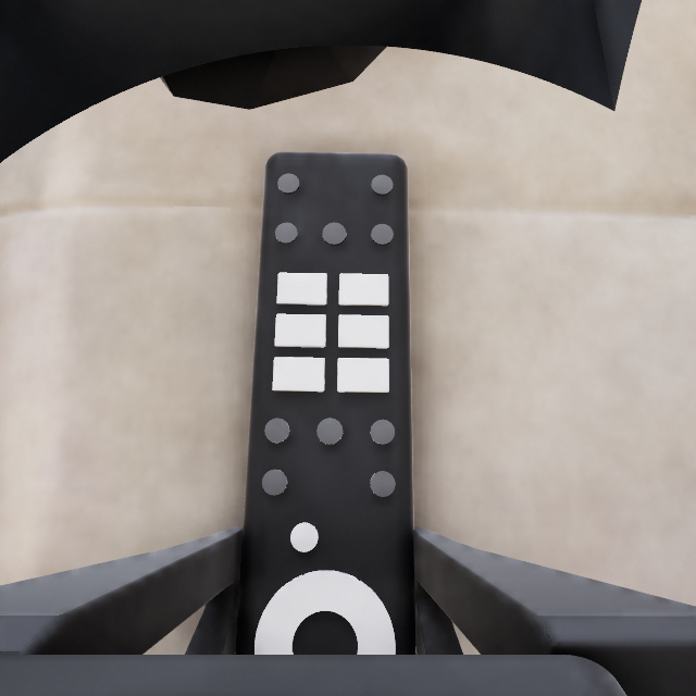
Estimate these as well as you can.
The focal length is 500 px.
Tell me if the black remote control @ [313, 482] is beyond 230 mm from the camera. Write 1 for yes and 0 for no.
0

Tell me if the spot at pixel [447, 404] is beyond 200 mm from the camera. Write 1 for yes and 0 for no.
0

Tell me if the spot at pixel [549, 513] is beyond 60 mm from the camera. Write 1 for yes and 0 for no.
1

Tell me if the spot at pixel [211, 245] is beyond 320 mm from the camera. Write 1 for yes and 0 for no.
0

